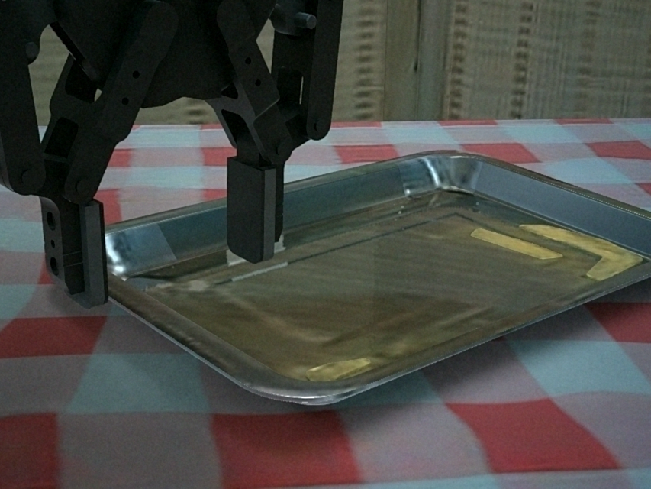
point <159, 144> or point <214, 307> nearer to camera point <214, 307>
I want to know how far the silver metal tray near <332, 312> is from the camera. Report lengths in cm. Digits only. 42.4
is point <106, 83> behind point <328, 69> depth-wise No
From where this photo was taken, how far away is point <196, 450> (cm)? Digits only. 33.2
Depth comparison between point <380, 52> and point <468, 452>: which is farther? point <380, 52>
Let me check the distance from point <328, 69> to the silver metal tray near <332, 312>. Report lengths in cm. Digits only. 10.2
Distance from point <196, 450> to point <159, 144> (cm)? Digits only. 35.6
